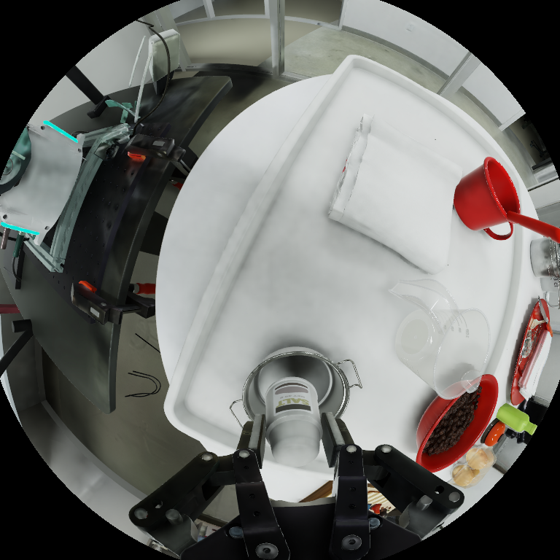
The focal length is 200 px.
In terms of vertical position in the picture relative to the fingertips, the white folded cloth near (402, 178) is further up.
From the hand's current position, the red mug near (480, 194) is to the right.
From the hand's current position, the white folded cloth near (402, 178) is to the right.
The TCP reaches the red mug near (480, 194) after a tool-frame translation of 233 mm to the right, 206 mm up and 23 mm forward.
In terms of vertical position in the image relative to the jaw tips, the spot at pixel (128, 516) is further down.
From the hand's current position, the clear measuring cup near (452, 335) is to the right.
